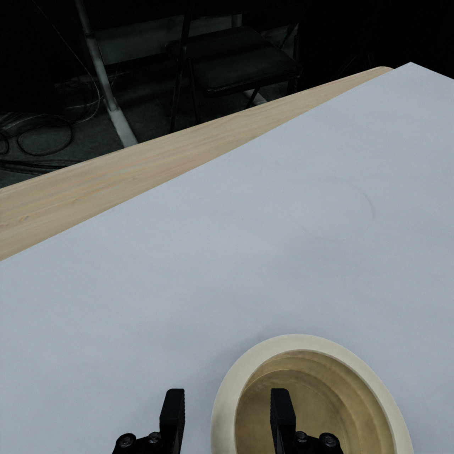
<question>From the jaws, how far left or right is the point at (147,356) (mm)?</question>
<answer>left by 70 mm</answer>
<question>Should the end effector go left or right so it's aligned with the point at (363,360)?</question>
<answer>right</answer>
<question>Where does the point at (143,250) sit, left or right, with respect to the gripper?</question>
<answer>left</answer>
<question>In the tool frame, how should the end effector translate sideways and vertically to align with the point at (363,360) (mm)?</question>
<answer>right by 116 mm / down by 48 mm</answer>
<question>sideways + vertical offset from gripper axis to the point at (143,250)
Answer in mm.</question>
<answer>left by 92 mm / up by 26 mm</answer>
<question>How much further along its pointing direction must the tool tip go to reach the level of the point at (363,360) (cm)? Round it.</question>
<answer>11 cm</answer>
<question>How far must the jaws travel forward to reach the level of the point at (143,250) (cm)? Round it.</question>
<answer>20 cm</answer>
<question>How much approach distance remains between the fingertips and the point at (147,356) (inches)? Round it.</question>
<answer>5 in</answer>
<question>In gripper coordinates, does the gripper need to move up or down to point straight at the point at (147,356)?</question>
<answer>down</answer>
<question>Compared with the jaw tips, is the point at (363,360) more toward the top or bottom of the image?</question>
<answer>top</answer>
